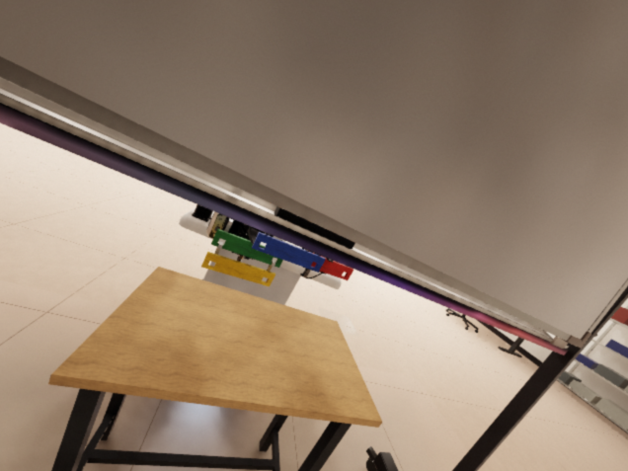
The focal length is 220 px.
Q1. Depth-wise, which is further back, point (x=14, y=42) or the yellow slat at (x=247, y=271)?
A1. the yellow slat at (x=247, y=271)

Q2. Estimate how far from the lens the blue slat at (x=292, y=256) is. Report lengths in inches.
A2. 18.9 inches

Q3. Hey, which is nearer the camera, point (x=547, y=278) or point (x=591, y=131)?
A3. point (x=591, y=131)

Q4. From where this photo was taken, how far away is the desk at (x=245, y=360)? Report lengths in inches.
A4. 19.9 inches

Q5. If I'm looking through this camera, how far away is point (x=42, y=455)? Report lengths in inches.
A5. 25.6 inches

Q6. What depth would a depth sensor at the camera report for the green slat at (x=245, y=245)? Report lengths in inches.
A6. 19.3 inches

Q7. Tell me which of point (x=311, y=219) and point (x=256, y=318) is more distant from the lens.
A7. point (x=256, y=318)

